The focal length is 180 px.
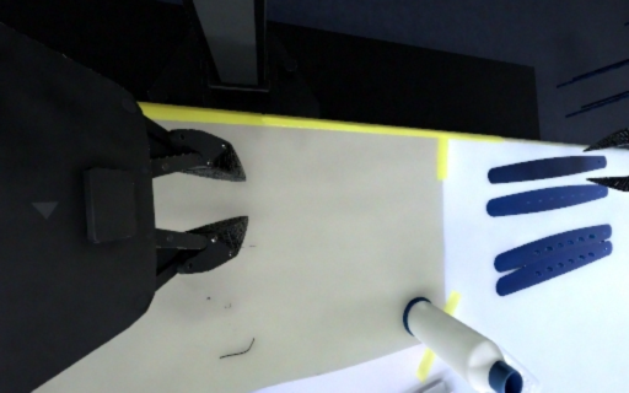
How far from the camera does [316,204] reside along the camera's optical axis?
0.244 metres

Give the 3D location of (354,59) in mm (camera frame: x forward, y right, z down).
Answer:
(1111, 242, -831)

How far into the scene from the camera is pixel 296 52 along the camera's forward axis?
1016mm

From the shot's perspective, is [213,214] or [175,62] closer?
[213,214]

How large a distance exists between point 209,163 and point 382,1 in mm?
1710

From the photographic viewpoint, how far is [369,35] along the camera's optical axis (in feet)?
3.779

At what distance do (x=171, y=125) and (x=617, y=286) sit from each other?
959mm

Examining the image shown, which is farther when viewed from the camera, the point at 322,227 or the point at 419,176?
the point at 419,176

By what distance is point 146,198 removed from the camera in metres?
0.066

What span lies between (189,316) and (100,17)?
4.370ft

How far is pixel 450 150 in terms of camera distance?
0.309 meters

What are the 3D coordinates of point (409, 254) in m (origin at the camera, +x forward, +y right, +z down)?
(0.281, 0.146, 0.090)

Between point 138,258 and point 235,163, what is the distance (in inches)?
4.34

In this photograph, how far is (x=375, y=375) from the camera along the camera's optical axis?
0.857 feet

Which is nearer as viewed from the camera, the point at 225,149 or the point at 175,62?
the point at 225,149

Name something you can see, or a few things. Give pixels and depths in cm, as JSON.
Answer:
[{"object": "white thread spool", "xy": [471, 364], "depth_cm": 18.8}, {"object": "blue strap", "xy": [504, 264], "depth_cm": 33.3}]

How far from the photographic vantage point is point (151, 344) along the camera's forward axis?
7.57 inches

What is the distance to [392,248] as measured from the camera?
0.273 m
